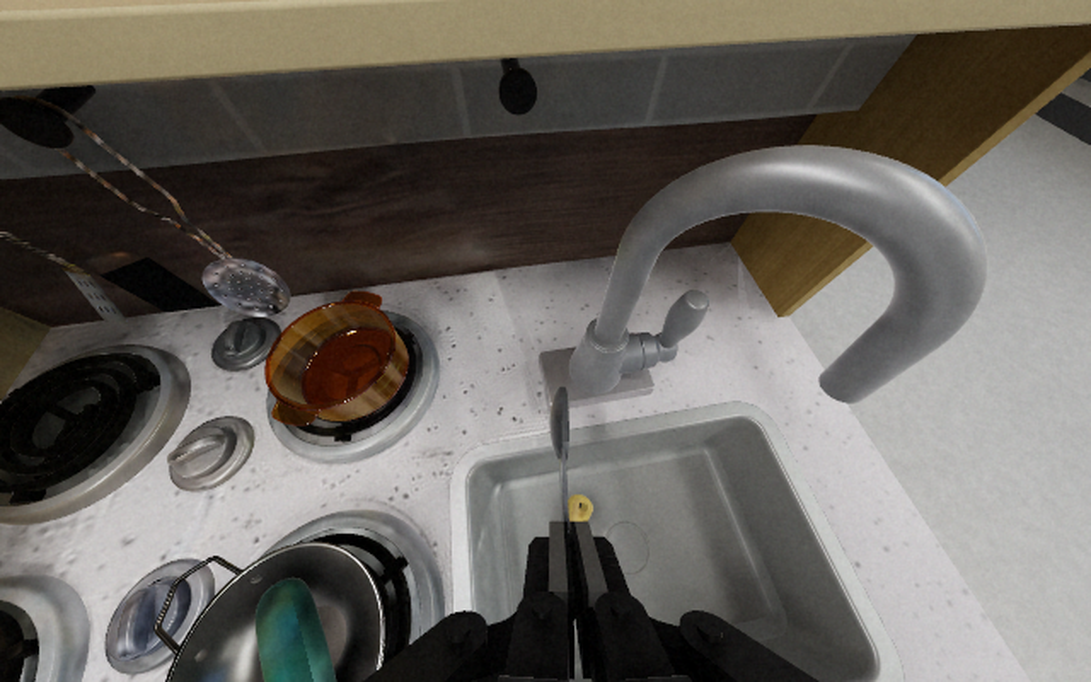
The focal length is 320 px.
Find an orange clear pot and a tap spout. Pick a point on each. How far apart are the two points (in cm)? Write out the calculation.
Orange clear pot: pixel (338, 370), depth ≈ 25.5 cm
Tap spout: pixel (933, 275), depth ≈ 9.3 cm
Difference across the image ≈ 28.1 cm
Depth difference = 25.5 - 9.3 = 16.2 cm
Total distance = sqrt(difference across the image^2 + depth difference^2) = sqrt(28.1^2 + 16.2^2) = 32.4 cm
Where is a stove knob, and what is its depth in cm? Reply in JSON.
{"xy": [215, 450], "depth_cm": 23.3}
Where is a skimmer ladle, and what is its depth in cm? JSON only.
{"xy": [277, 283], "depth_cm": 22.9}
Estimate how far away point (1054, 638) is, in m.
0.666
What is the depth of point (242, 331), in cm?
28.1
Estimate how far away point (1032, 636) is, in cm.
66.7
